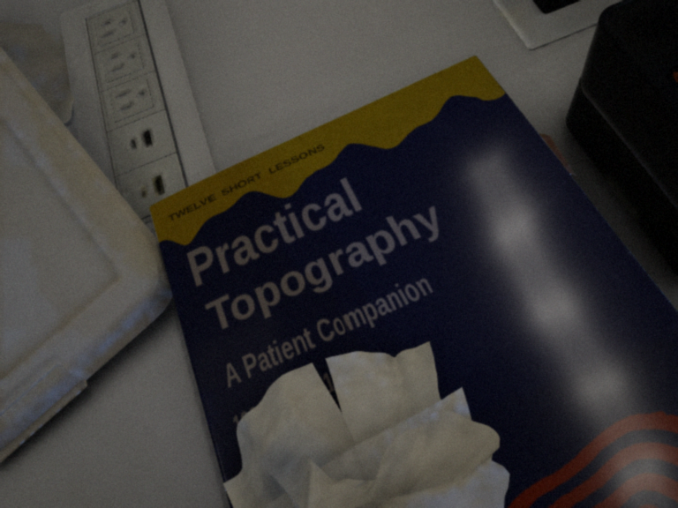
Which is the more faraway one, point (541, 353) or point (427, 186)?
=> point (427, 186)
Depth difference? point (318, 124) vs. point (233, 376).
=> approximately 107mm
How far off is point (477, 227) from whoever took this picture?
=> approximately 237mm
Distance of point (598, 296) from the lens?
=> approximately 214mm
